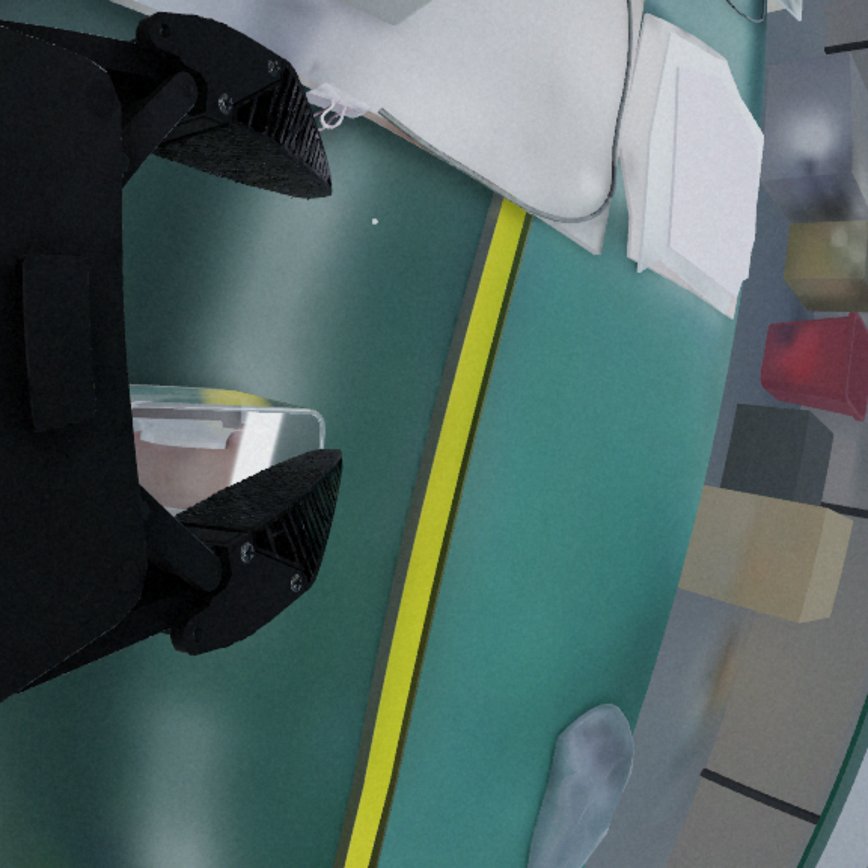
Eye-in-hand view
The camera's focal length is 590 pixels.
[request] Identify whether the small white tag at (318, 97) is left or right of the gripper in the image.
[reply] Easy: left.
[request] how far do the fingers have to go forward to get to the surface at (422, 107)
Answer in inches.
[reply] 7.7 in or so.
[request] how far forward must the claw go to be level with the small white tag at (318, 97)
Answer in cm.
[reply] Around 13.6 cm to go.
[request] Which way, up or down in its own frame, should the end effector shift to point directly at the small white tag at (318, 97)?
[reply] Shift up.
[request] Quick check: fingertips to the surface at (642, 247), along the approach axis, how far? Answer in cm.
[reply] 39.3 cm more.
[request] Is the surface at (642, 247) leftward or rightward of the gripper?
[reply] Right, I think.
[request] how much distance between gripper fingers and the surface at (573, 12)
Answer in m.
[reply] 0.449 m in a straight line.
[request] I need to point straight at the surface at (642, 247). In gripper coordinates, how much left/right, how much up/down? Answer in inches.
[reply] Move 4.8 in to the right and 2.8 in up.
